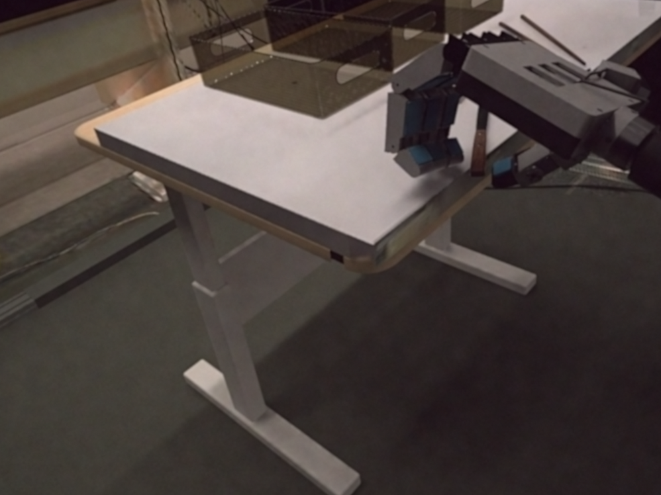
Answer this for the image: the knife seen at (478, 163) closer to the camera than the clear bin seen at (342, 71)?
Yes.
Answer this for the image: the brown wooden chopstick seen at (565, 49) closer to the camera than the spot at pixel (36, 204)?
Yes.
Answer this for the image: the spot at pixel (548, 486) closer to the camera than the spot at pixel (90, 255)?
Yes.
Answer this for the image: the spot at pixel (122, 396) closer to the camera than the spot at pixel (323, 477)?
No.
